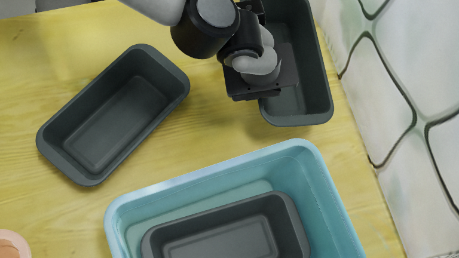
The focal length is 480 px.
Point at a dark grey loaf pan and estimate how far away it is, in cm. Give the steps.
Location: (156, 89)
Endpoints: (57, 168), (167, 58)
Size in pixels = √((167 − 57)² + (168 − 58)²) = 156 px
Real size ≈ 25.5 cm
Distance = focal length × real size / size in pixels = 480 × 25.5 / 156 = 78.5 cm
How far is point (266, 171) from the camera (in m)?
0.80
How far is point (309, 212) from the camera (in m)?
0.75
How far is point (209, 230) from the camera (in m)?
0.80
